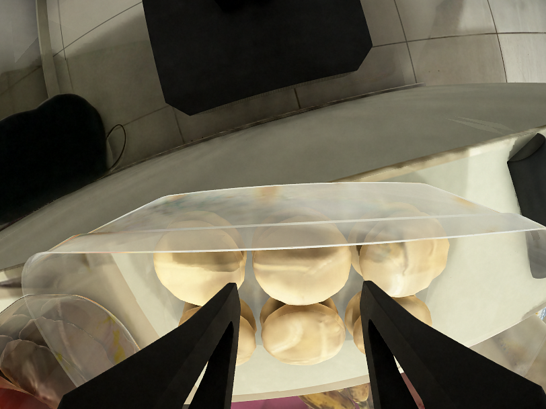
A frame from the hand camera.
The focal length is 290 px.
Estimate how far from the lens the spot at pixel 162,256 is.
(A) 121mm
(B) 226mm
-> A
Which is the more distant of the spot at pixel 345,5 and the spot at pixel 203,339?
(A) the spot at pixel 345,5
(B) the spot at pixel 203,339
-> A
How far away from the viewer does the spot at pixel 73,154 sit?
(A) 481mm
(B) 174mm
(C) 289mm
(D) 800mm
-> D
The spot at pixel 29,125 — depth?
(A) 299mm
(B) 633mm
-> B
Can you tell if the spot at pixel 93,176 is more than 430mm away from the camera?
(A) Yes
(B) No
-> A
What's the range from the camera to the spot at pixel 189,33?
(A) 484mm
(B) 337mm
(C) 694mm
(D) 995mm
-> C
